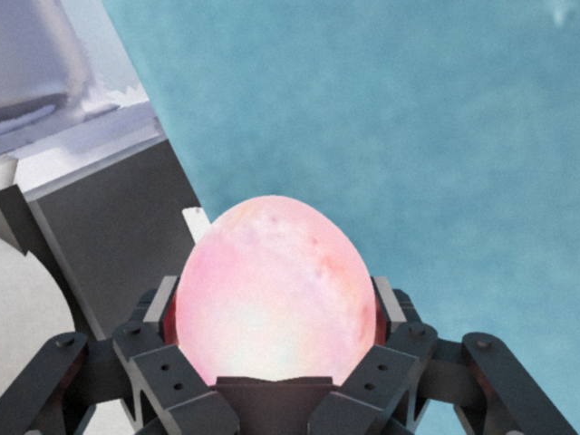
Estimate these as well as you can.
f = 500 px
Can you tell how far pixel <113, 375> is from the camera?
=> 14.8 centimetres.
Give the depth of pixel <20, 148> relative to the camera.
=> 47.5 centimetres.
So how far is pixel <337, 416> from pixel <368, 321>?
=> 6.6 centimetres.
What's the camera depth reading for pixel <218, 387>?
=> 12.9 centimetres.
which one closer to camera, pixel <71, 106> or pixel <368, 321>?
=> Pixel <368, 321>.
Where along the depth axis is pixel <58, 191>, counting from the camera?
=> 38.0 centimetres.
